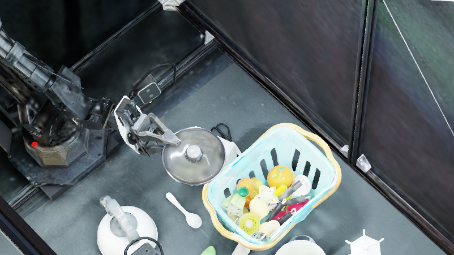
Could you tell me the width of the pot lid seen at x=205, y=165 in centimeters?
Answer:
Around 12 cm
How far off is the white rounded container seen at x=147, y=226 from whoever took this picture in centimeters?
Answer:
Around 231 cm
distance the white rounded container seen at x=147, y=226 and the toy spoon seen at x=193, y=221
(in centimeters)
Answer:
Around 11 cm
